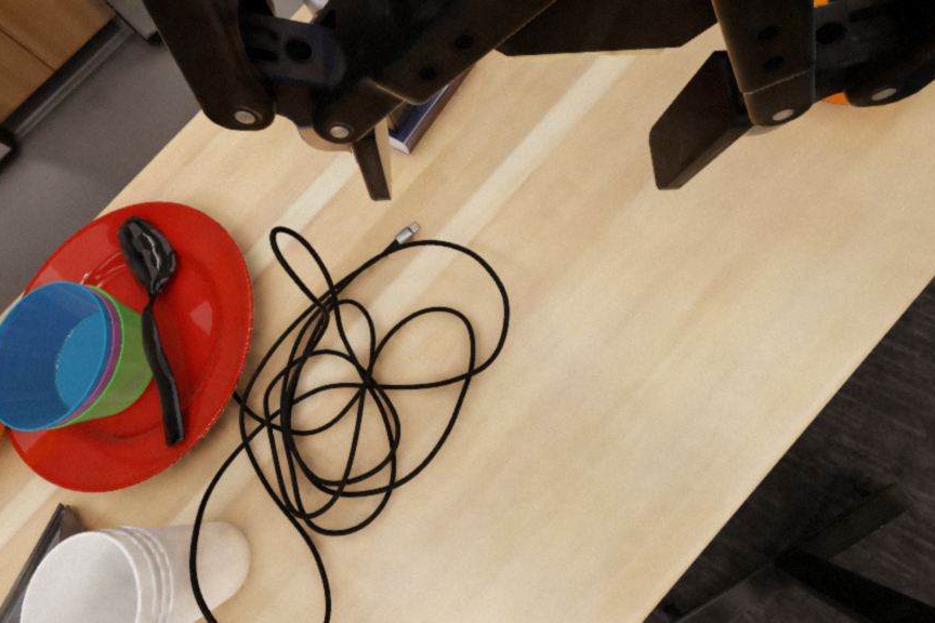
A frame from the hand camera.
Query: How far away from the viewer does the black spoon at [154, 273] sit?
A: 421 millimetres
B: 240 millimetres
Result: A
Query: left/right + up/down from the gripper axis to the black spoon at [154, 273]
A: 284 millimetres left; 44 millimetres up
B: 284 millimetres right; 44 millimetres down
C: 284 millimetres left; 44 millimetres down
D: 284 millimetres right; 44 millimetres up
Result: A
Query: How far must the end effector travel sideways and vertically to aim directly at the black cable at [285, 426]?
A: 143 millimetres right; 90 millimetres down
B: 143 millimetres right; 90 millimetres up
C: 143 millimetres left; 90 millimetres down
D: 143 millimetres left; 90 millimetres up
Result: C
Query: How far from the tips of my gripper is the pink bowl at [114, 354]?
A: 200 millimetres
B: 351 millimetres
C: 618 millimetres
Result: B
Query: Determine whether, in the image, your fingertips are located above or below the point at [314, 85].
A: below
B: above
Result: A
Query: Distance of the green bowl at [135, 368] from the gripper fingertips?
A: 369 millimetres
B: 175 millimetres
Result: A
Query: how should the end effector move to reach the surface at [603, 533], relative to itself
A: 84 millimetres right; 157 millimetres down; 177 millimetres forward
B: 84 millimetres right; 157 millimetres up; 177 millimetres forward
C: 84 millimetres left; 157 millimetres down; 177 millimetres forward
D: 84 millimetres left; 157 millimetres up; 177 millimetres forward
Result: A
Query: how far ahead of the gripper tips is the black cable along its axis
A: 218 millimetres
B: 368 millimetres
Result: A
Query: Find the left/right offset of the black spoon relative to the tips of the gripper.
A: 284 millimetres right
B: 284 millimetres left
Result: B
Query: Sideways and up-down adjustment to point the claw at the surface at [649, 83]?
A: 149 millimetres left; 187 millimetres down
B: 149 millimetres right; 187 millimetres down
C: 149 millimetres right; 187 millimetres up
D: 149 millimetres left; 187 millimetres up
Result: C
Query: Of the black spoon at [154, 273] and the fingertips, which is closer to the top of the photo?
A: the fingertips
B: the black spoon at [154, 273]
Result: A
